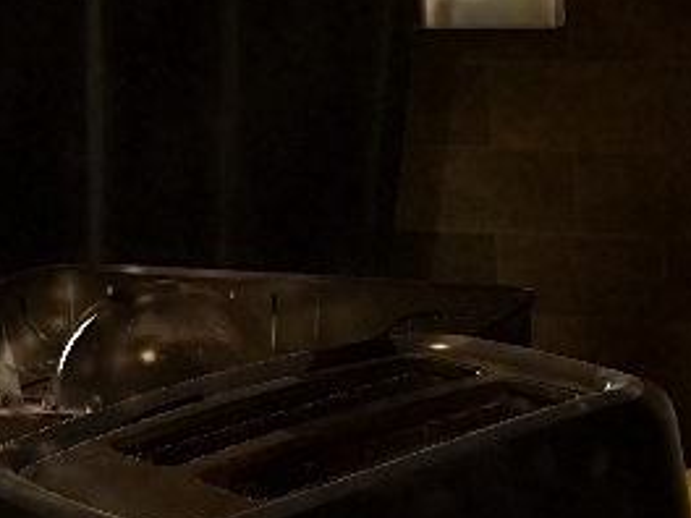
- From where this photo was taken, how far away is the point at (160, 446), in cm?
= 68
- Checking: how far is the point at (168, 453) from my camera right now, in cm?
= 69
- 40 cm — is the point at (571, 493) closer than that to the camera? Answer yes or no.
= No
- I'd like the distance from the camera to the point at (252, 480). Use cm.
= 65
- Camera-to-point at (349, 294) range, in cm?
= 112
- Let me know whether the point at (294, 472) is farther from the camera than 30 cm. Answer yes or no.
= Yes
